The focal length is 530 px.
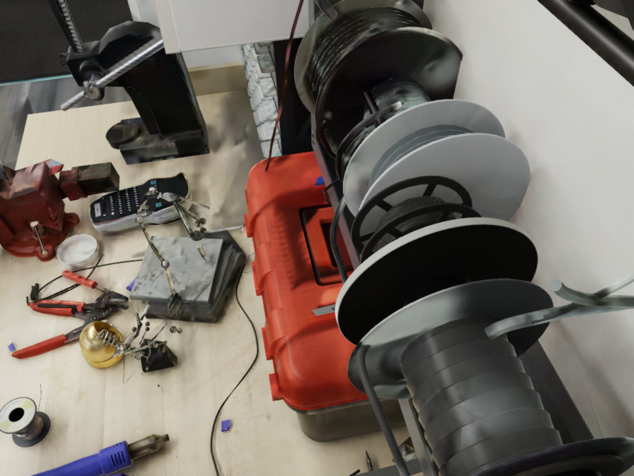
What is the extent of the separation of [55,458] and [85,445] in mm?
44

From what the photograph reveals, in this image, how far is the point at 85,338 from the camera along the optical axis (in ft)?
2.789

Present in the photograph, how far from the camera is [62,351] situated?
35.82 inches

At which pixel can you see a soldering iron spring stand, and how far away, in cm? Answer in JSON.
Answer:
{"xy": [163, 355], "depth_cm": 86.6}

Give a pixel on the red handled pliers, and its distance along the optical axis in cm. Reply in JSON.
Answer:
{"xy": [59, 341], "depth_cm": 90.8}

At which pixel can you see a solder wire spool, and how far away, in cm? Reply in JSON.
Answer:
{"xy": [18, 408], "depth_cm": 78.7}

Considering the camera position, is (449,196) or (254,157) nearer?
(449,196)

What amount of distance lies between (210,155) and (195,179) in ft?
0.287

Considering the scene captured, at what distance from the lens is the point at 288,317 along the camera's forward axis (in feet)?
2.273

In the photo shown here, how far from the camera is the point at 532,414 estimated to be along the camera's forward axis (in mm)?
335

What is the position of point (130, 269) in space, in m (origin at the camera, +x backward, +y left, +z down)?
(-1.026, 0.362, 0.062)

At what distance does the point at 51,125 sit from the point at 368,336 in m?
1.253

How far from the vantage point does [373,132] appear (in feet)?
1.614

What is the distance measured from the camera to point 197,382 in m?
0.868

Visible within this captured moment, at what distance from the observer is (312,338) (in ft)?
2.198

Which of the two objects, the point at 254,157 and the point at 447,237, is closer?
the point at 447,237

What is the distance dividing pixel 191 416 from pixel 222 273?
26.9 cm

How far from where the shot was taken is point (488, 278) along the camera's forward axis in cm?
44.0

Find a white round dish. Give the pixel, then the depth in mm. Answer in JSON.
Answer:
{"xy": [69, 251], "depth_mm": 1056}

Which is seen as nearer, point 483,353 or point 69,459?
point 483,353

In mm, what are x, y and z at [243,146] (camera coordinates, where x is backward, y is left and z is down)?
(-1274, 179, -220)
